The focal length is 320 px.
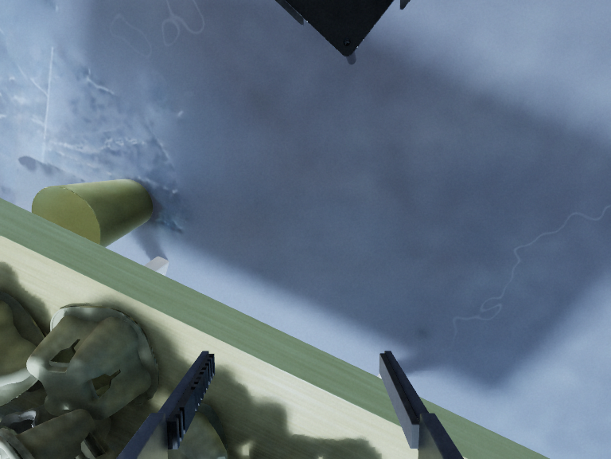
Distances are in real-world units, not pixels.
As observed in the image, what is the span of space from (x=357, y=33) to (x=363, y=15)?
0.027 metres

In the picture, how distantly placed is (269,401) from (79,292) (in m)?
0.200

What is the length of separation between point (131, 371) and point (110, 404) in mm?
29

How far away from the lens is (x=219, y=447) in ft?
0.860

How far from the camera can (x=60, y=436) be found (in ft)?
0.781

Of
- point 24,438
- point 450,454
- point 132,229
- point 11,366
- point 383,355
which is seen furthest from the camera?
point 132,229

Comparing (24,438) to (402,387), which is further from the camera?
(24,438)

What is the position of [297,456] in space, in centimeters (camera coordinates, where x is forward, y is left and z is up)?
(31.0, 0.8, -22.1)

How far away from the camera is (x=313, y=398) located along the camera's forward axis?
0.282 meters

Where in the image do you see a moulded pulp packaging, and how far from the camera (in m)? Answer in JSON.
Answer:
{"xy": [112, 340], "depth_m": 0.275}

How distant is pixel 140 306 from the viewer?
0.284m

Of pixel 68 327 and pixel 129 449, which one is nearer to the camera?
pixel 129 449

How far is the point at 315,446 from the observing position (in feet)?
0.989

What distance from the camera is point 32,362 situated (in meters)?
0.263

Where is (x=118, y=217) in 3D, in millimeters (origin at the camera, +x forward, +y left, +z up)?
(932, 549, 36)

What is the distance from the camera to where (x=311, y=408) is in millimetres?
287

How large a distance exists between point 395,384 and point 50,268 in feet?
1.013

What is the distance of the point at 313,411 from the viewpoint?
28.7cm
